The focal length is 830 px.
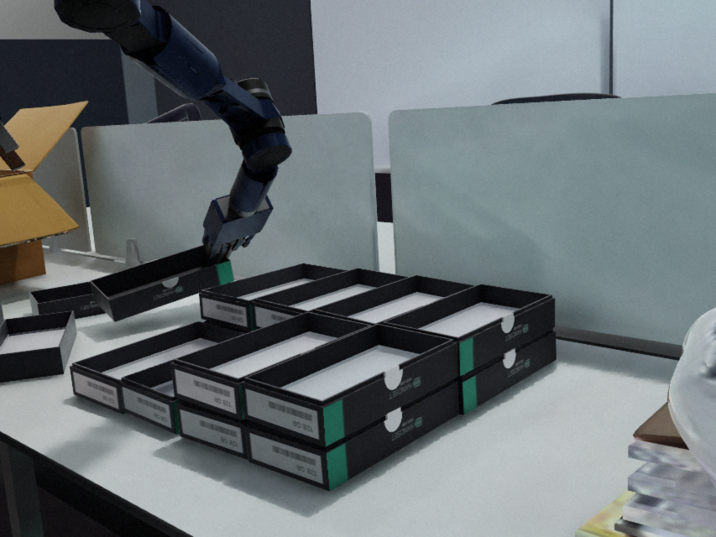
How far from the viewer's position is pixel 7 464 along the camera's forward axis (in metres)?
1.800

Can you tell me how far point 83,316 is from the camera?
1376 mm

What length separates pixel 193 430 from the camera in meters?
0.845

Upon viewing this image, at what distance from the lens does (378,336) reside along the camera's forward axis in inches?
36.06

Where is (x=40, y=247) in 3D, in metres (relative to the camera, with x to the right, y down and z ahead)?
(-0.663, -0.043, 1.731)

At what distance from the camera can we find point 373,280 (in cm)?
118.1

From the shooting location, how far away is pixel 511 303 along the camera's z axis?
1031mm

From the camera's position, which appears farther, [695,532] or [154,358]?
[154,358]

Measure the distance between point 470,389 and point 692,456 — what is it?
11.46 inches

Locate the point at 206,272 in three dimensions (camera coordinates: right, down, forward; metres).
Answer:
(-0.237, 0.006, 1.306)

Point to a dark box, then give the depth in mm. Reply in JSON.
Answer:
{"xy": [191, 276], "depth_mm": 1293}

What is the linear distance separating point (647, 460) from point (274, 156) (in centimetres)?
62.0

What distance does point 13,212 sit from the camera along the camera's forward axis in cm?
156.5

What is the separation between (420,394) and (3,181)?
115.9 centimetres

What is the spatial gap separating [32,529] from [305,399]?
139.2 cm

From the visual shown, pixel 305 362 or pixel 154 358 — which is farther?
pixel 154 358

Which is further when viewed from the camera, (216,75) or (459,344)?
(216,75)

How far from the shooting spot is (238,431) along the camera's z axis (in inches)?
31.35

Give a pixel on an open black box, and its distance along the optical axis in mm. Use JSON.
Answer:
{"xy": [349, 400], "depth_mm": 733}
